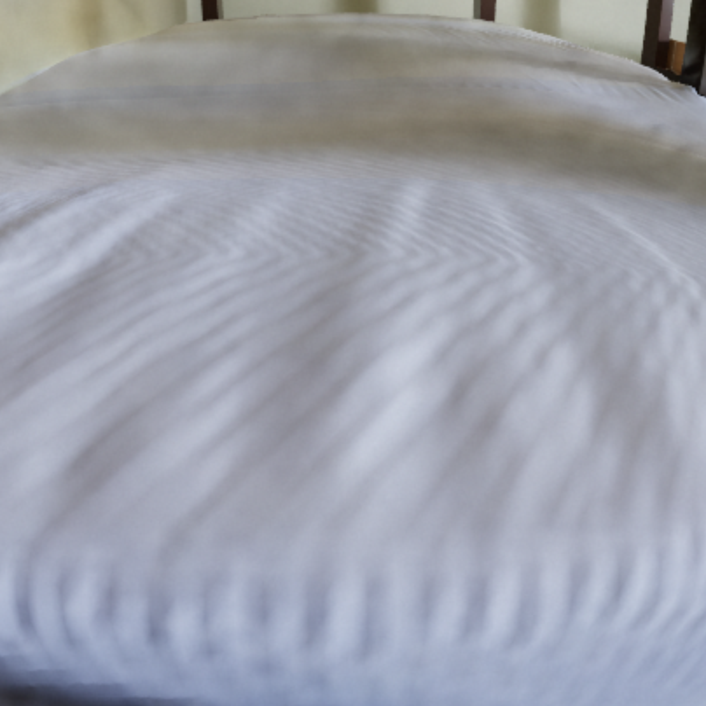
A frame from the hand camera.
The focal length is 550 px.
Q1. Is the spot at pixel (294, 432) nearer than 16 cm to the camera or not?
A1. yes

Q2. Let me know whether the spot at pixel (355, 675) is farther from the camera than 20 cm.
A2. no

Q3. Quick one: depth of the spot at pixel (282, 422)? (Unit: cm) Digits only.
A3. 7.9

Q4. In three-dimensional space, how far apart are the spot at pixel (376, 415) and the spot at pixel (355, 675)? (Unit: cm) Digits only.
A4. 3.7

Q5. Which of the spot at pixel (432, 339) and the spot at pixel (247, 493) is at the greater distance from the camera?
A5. spot at pixel (432, 339)

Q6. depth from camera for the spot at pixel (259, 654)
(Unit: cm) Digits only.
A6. 5.9

